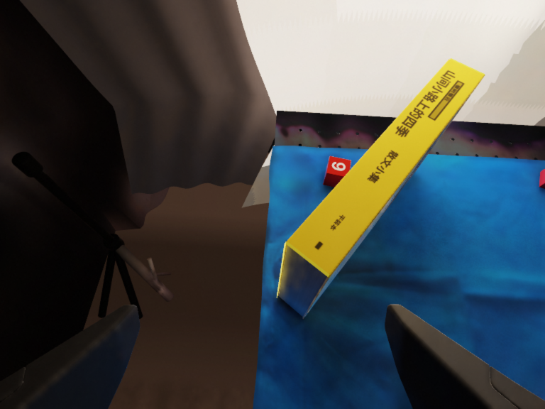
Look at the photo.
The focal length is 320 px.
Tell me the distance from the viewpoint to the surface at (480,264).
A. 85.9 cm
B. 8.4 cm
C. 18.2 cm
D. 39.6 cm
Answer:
D. 39.6 cm
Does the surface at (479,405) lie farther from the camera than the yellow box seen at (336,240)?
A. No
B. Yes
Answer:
A. No
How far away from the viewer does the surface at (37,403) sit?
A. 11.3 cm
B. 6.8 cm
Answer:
B. 6.8 cm
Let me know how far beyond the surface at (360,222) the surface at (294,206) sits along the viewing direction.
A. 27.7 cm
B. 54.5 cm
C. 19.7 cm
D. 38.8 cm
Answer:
C. 19.7 cm
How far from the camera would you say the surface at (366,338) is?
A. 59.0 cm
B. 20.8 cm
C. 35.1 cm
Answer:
C. 35.1 cm
